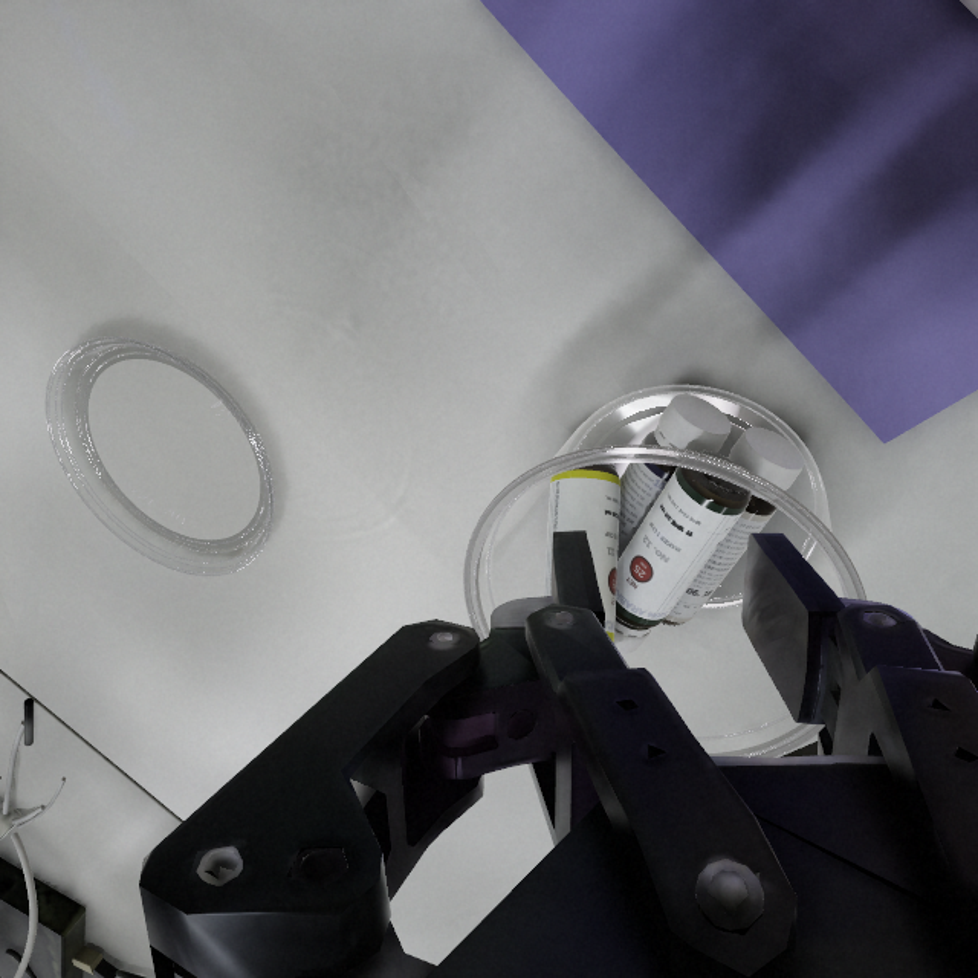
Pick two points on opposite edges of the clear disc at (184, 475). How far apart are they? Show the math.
Physical size ≈ 12.2 cm
Edge pixels: (63, 354), (261, 552)
Size in the image = √((261 − 63)² + (552 − 354)²) = 280 px
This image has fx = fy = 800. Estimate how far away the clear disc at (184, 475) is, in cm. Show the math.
Depth = focal length × physical size / size in the image = 800 × 12.2 / 280 = 34.9 cm
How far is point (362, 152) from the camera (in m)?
0.27
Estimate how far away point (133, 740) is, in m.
0.52
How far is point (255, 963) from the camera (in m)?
0.07
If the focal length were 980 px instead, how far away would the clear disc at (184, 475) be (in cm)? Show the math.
Depth = focal length × physical size / size in the image = 980 × 12.2 / 280 = 42.7 cm
